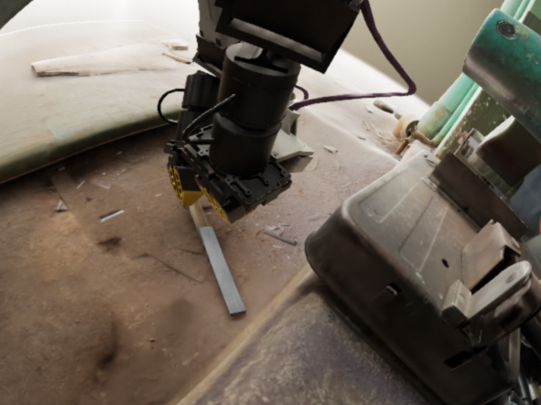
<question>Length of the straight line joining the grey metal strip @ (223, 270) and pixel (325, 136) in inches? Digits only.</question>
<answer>24.6</answer>
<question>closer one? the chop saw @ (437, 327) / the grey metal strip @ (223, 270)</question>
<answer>chop saw</answer>
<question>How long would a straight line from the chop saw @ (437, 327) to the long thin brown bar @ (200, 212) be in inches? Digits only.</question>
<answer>15.3</answer>
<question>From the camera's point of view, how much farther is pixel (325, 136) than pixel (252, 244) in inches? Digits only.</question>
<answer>16.7</answer>
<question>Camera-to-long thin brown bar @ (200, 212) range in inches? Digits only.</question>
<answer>19.1</answer>
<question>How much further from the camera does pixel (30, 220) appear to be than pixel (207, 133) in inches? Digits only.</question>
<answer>1.8</answer>
